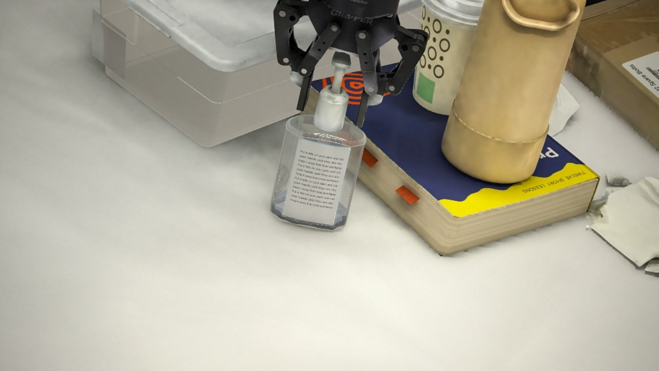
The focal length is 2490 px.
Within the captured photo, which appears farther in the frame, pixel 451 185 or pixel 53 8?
pixel 53 8

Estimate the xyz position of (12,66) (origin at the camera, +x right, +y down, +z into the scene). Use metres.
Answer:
(-0.312, -0.118, 2.452)

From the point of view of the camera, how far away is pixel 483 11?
90.38 inches

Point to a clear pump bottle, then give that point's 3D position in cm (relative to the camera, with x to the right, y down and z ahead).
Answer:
(313, 199), at (-1.5, 1.3, 229.9)

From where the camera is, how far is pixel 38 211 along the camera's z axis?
7.426ft

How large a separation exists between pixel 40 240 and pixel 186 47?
238 millimetres

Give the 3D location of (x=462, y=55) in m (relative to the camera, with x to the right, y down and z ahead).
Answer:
(0.128, -0.125, 2.396)

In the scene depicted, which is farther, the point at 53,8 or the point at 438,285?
the point at 53,8

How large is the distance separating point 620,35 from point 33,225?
0.712 m

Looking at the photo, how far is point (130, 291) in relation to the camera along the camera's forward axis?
2192 mm

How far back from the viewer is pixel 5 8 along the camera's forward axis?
2538mm

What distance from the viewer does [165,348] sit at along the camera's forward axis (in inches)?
84.10

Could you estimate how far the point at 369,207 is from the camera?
2.370m

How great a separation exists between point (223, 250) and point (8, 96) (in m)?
0.293

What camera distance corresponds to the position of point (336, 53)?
2245 mm

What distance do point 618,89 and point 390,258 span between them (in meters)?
0.404

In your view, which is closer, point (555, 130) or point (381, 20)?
point (381, 20)

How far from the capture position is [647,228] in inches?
94.74
